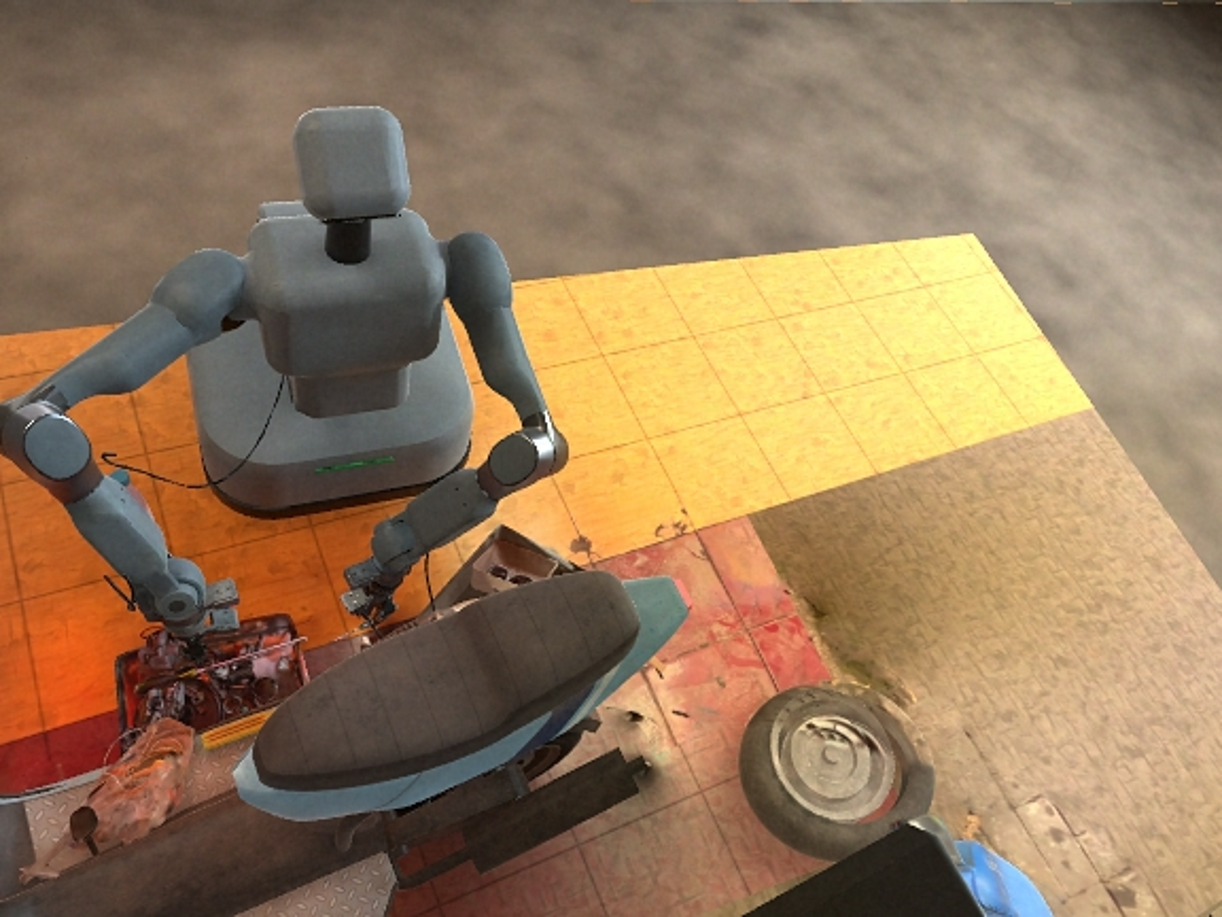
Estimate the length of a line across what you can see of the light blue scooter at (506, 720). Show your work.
True size ≈ 57.2 cm
Edges: (301, 823), (668, 640)
Size in the image = √((668 - 301)² + (823 - 640)²) = 410 px
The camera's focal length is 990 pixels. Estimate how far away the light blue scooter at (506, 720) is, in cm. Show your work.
Distance = focal length × true size / size in the image = 990 × 57.2 / 410 = 138.1 cm
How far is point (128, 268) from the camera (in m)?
2.471
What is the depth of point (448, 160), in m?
2.954
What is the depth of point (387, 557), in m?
1.836
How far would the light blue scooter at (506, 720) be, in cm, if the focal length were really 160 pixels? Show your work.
Distance = focal length × true size / size in the image = 160 × 57.2 / 410 = 22.3 cm
